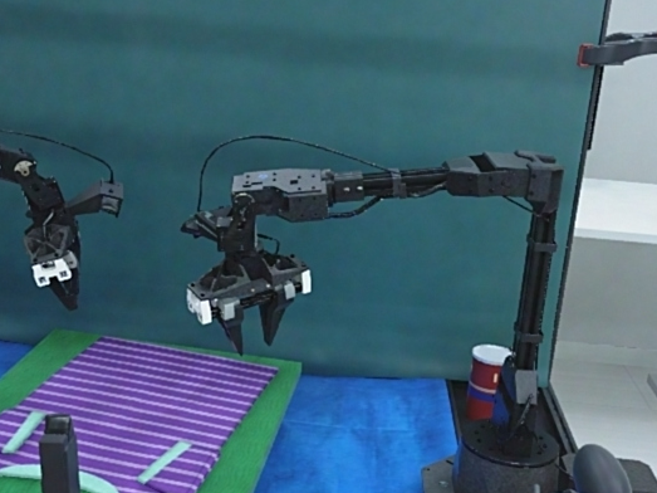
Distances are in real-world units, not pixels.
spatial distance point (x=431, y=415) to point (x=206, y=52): 0.66 m
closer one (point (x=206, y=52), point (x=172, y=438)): point (x=172, y=438)
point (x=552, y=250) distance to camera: 1.18 m
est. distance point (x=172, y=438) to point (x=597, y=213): 2.07 m
